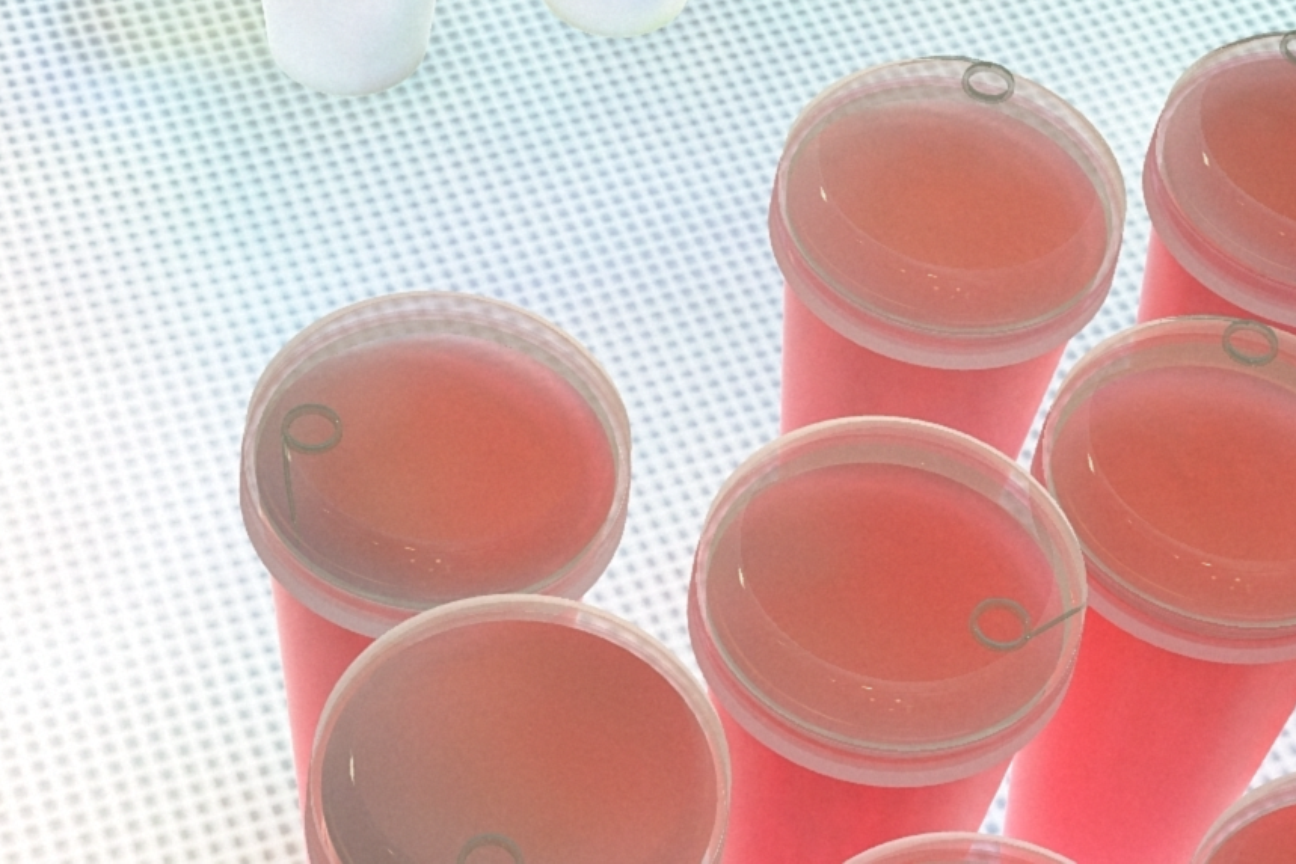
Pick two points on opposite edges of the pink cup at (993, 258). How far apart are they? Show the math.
Real span ~ 8.8 cm
Opposite edges: (769, 234), (1114, 272)
Span in the image = sqrt((1114 - 769)**2 + (272 - 234)**2) = 347 px
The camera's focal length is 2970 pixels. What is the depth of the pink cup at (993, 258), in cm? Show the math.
Distance from the camera = focal length * real span / span in the image = 2970 * 8.8 / 347 = 75.3 cm
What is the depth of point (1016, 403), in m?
0.780
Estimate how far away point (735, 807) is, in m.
0.715
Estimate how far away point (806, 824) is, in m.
0.694
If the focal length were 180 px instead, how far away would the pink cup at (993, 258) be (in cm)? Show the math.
Distance from the camera = focal length * real span / span in the image = 180 * 8.8 / 347 = 4.6 cm
